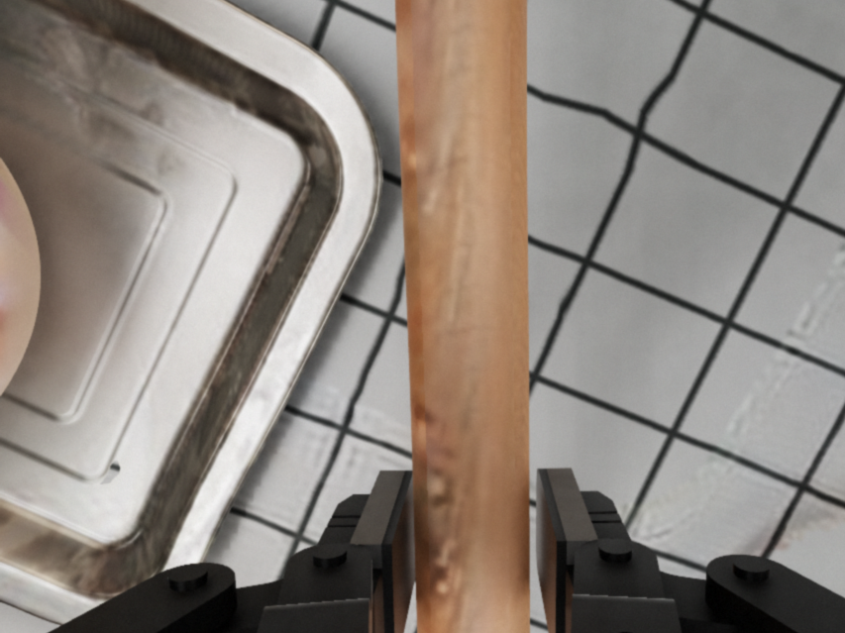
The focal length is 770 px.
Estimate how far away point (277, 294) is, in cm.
21.7
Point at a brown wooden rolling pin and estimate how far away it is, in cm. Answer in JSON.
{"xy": [450, 28], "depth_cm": 12.0}
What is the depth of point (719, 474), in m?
0.24
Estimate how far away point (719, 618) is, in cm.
10.5
